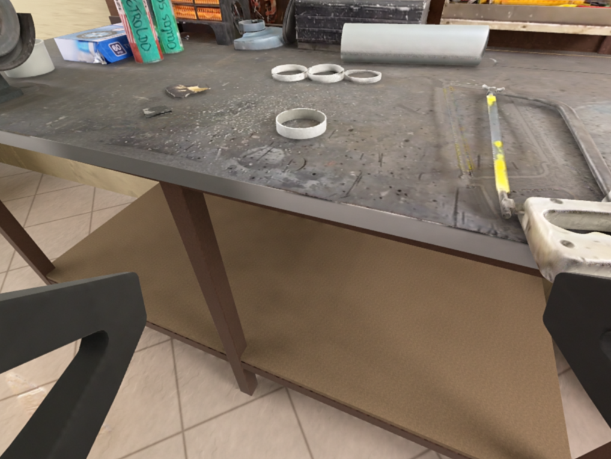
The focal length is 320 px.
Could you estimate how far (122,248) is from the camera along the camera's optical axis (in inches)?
48.08

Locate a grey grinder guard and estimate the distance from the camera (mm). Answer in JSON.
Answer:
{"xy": [249, 40], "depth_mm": 832}

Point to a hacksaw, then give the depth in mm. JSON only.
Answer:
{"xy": [545, 219], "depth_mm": 274}

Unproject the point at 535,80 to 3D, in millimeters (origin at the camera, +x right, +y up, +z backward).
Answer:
(446, 288, -619)

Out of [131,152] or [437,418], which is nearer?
[131,152]

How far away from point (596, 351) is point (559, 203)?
11.52 inches

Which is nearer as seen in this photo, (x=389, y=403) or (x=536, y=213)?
(x=536, y=213)

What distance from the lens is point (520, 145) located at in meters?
0.43

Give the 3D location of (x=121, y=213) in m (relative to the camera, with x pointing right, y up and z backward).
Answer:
(-0.799, 0.068, -1.381)

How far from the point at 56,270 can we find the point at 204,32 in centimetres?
97.6

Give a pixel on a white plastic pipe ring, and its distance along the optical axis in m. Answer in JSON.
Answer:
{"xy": [316, 130], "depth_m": 0.453}

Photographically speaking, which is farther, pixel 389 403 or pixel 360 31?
pixel 389 403

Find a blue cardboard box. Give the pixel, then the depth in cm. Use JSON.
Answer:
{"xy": [91, 43], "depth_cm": 75.5}

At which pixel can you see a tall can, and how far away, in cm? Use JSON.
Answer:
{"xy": [140, 36], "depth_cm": 74.2}

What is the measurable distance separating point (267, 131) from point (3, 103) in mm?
527

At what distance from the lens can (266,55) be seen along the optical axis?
809mm

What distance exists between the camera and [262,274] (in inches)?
43.54

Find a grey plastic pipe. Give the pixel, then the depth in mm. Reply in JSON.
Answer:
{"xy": [392, 44], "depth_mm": 681}

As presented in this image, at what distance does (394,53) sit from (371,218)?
526 mm

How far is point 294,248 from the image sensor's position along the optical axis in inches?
47.21

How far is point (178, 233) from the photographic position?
127.6cm

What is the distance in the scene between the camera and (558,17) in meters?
0.69

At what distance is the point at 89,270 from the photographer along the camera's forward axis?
1140mm
